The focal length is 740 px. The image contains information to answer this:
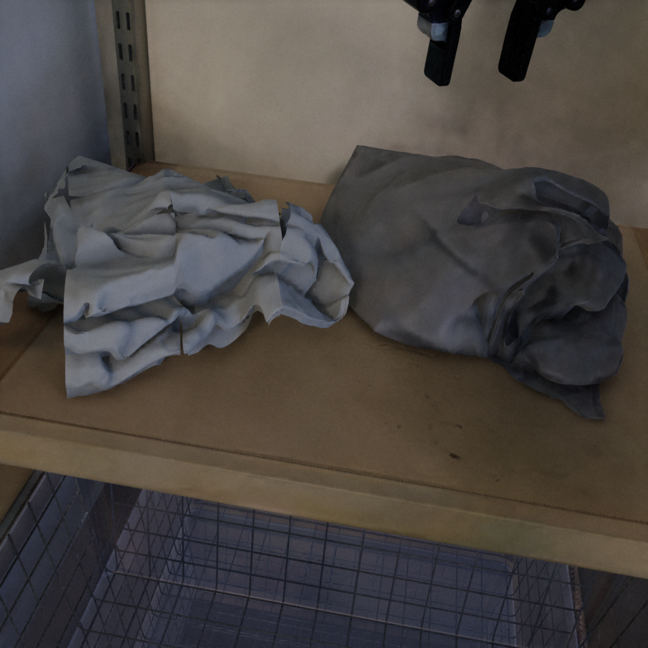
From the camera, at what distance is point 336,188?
30.00 inches

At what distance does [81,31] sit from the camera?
2.508 ft

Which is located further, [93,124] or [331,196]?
[93,124]

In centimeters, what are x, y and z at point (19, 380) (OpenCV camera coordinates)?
(-21.7, 4.0, 52.8)

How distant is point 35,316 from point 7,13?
10.31 inches

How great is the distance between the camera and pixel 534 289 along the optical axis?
21.63 inches

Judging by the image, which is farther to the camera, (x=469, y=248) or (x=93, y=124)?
(x=93, y=124)

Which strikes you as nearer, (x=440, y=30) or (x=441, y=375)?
(x=440, y=30)

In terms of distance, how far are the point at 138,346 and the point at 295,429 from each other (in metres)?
0.122

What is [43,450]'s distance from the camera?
19.34 inches

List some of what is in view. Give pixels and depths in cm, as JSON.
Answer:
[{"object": "light grey cloth", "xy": [218, 231], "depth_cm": 51.4}]

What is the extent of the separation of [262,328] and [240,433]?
123 mm

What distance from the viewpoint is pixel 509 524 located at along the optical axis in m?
0.459

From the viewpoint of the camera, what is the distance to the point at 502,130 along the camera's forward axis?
0.792m

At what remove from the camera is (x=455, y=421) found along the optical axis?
0.525m

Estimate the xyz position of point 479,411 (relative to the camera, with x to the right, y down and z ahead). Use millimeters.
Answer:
(113, 64, 536)

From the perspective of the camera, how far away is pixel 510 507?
1.525ft

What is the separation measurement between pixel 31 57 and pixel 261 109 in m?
0.246
